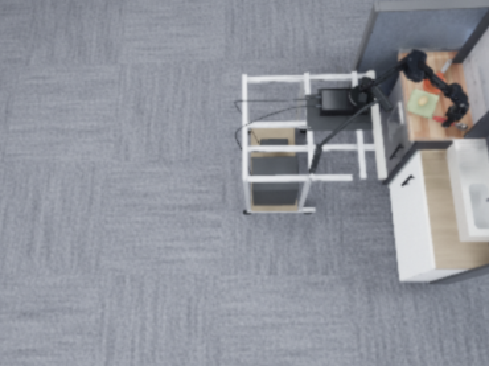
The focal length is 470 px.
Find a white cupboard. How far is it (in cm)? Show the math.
Position in the image: (407, 231)
Edges: (404, 167), (417, 274)
Span in pixels = √((417 - 404)² + (274 - 167)²) = 108 px
True span ≈ 46.2 cm
Distance = focal length × true span / span in pixels = 470 × 46.2 / 108 = 201.1 cm
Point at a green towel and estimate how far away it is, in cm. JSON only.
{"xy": [431, 106], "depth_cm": 185.1}
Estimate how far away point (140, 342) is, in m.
2.221
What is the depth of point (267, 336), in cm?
219.1
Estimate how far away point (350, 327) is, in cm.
217.8
